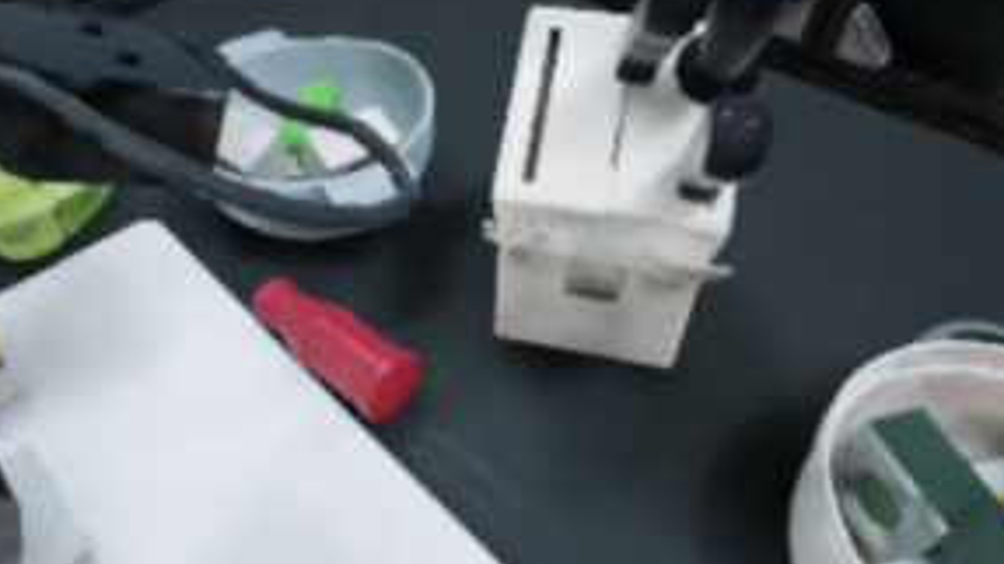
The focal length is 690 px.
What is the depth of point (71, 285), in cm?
31.5
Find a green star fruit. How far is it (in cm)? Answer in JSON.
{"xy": [33, 229], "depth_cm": 32.1}
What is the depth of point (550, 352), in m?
0.293
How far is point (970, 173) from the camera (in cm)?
36.8
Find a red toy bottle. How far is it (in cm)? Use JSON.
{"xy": [365, 359], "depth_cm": 26.0}
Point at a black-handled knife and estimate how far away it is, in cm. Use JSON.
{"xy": [729, 134], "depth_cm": 14.6}
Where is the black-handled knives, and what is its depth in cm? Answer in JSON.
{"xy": [676, 5], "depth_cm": 15.5}
